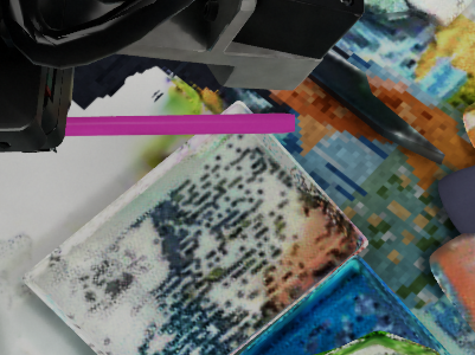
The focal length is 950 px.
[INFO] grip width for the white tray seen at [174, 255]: 8.3 centimeters.
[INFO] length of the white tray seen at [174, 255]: 11.8 centimeters.
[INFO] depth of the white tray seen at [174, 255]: 40.4 centimeters.
